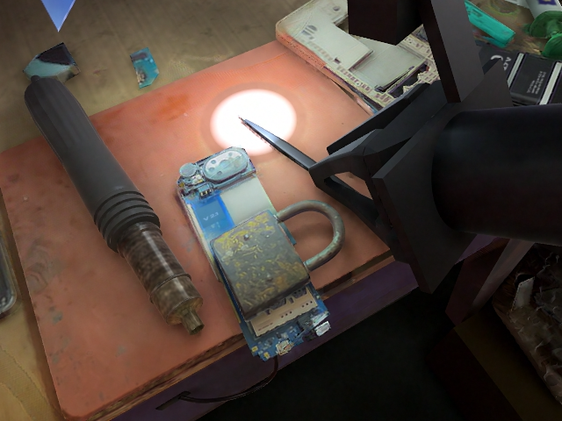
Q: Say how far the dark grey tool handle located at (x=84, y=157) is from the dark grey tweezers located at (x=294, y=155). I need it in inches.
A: 5.2 inches.
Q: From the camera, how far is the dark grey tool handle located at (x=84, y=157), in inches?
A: 11.1 inches.
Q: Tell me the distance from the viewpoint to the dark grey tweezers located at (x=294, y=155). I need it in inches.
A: 12.0 inches.
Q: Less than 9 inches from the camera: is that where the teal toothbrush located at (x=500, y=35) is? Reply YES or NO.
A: NO.
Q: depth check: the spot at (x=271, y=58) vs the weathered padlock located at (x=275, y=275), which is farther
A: The spot at (x=271, y=58).
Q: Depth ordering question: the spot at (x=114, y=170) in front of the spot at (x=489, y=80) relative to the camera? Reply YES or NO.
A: NO.
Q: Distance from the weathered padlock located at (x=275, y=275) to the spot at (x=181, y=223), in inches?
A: 3.1 inches.
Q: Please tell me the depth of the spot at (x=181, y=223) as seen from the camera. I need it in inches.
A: 11.4 inches.
